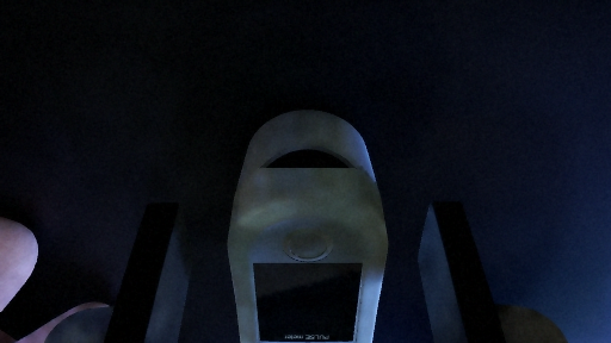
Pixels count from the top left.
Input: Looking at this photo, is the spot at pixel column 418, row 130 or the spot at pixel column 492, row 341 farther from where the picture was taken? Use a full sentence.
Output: Looking at the spot at pixel column 418, row 130 and the spot at pixel column 492, row 341, the one further back is the spot at pixel column 418, row 130.
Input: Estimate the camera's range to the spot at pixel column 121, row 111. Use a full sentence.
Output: In this image, the depth of the spot at pixel column 121, row 111 is roughly 12.6 cm.
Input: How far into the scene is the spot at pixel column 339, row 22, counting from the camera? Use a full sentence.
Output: Relative to the camera, the spot at pixel column 339, row 22 sits at a depth of 11.1 cm.
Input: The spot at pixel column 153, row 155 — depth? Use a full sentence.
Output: The estimated depth of the spot at pixel column 153, row 155 from the camera is 13.6 cm.
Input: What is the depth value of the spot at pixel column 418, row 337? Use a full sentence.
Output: The spot at pixel column 418, row 337 appears at a camera distance of 19.3 cm.
